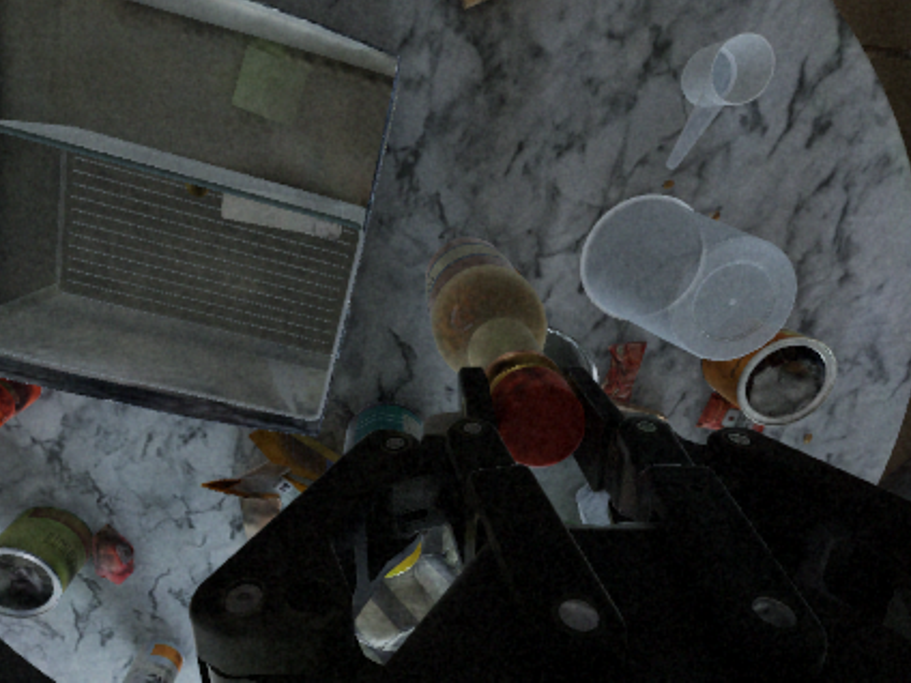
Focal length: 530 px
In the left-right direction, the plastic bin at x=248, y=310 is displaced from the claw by eighteen centimetres left.
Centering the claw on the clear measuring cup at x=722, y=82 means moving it twenty-two centimetres right and twelve centimetres up.
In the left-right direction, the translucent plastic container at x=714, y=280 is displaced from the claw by sixteen centimetres right.
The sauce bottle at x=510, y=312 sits four centimetres from the gripper's fingertips.
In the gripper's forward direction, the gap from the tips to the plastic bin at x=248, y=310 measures thirty-one centimetres.
